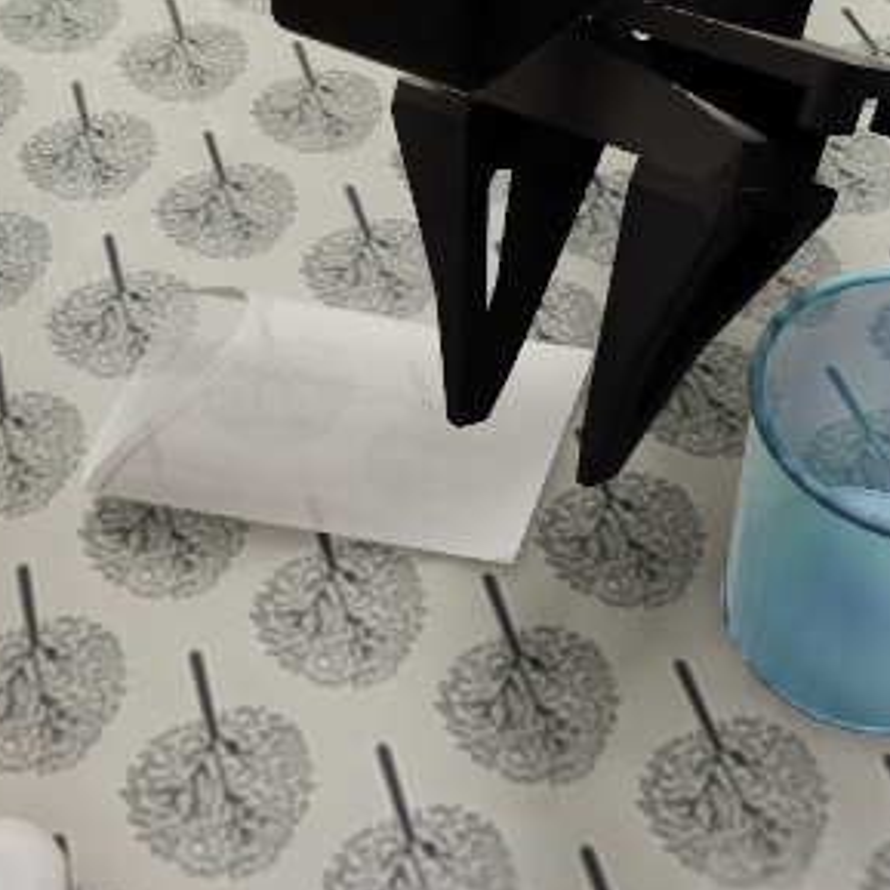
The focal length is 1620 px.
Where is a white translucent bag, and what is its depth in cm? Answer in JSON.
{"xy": [318, 392], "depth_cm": 45.2}
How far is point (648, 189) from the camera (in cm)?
30.1
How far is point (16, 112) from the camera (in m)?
0.63
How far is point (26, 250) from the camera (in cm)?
57.7
